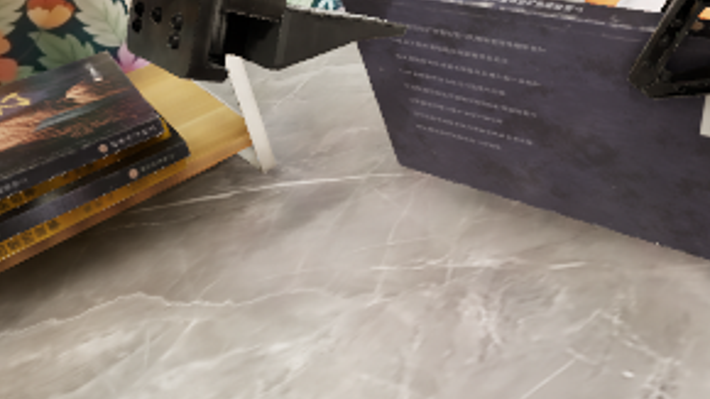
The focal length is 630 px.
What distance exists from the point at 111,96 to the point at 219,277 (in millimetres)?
149

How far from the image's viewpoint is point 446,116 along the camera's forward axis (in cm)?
35.0

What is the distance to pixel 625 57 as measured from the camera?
0.819 feet

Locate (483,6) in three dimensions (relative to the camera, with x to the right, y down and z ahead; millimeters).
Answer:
(58, -87, 271)

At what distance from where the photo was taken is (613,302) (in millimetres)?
347

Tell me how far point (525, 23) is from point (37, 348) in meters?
0.333

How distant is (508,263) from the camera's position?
1.256ft

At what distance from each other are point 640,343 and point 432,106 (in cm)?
16.4

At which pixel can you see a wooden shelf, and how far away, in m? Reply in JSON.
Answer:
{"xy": [214, 130], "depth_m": 0.490}

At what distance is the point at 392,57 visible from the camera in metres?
0.335

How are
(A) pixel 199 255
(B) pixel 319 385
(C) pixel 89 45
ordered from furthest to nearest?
(C) pixel 89 45 → (A) pixel 199 255 → (B) pixel 319 385

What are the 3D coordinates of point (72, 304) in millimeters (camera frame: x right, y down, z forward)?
(-175, 63, 423)

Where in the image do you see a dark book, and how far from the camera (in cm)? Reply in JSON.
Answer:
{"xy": [515, 67], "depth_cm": 29.0}

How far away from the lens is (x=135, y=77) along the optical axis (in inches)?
23.35

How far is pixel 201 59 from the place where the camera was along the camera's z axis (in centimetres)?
19.2

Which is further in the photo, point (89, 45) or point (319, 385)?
point (89, 45)

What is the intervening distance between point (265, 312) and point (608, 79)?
0.235 m

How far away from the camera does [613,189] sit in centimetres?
32.0

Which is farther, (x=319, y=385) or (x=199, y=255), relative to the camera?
(x=199, y=255)
